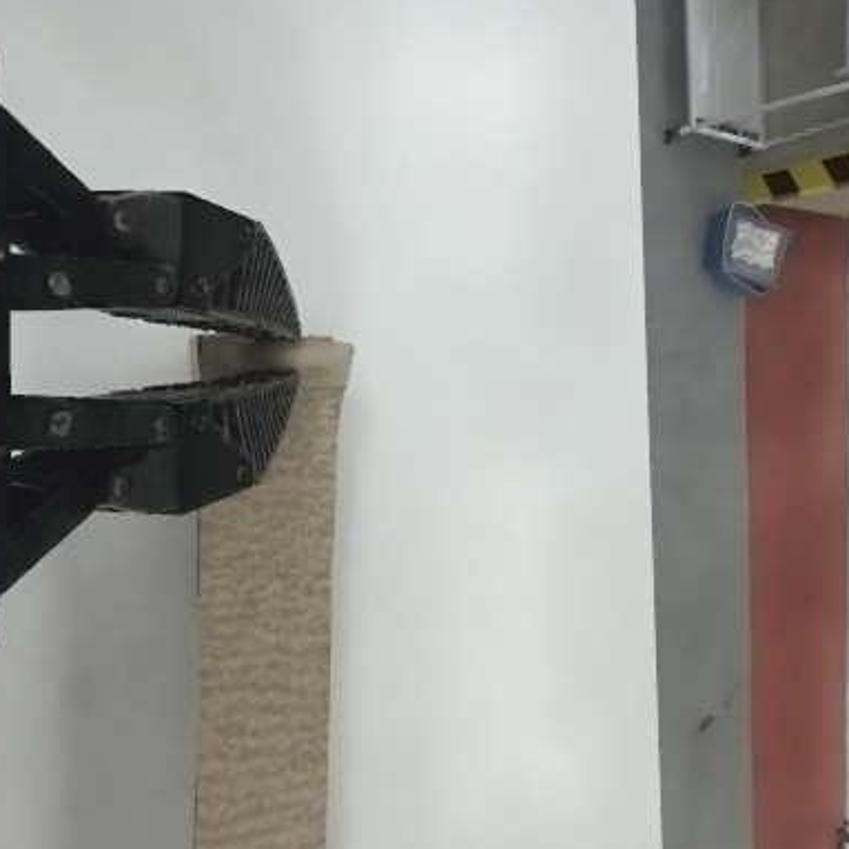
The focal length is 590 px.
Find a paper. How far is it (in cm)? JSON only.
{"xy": [743, 249], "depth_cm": 180.2}
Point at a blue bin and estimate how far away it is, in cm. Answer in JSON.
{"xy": [723, 282], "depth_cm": 183.7}
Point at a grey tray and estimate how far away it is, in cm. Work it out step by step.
Location: (759, 275)
Edges: (746, 283), (763, 221)
Size in pixels = sqrt((763 - 746)**2 + (283 - 221)**2) = 64 px
Actual size ~ 20.0 cm
Depth = focal length * actual size / size in pixels = 590 * 20.0 / 64 = 184.4 cm
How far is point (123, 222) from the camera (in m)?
0.11
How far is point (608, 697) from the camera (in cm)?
42.1
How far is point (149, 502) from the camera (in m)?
0.12
